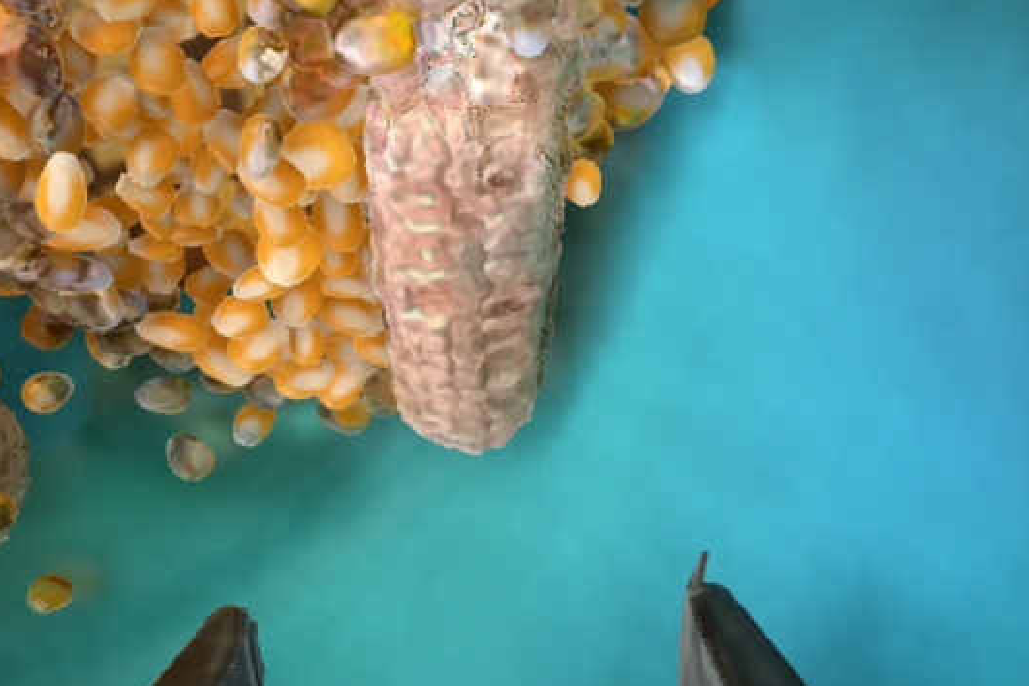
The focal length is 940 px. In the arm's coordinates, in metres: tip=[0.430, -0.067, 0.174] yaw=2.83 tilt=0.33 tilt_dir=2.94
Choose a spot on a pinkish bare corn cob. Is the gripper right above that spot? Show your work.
Pinkish bare corn cob: pixel (452, 314)
Where the gripper would land: (332, 286)
Offset right in the picture ≈ 0.016 m
Offset up in the picture ≈ 0.004 m
Picture right, in the arm's axes = (cos(yaw), sin(yaw)) = (cos(2.83), sin(2.83)) = (-0.952, 0.307)
Picture up, in the arm's axes = (-sin(yaw), cos(yaw)) = (-0.307, -0.952)
Move = offset right · picture right + offset up · picture up = 0.016 · (-0.952, 0.307) + 0.004 · (-0.307, -0.952) = (-0.016, 0.001) m
Target = tip + move = (0.430, -0.067) + (-0.016, 0.001) = (0.414, -0.066) m
Distance to move = √((-0.016)² + 0.001²) = 0.016 m
Lined up (within 0.02 m)? 0.016 < 0.02, so yes
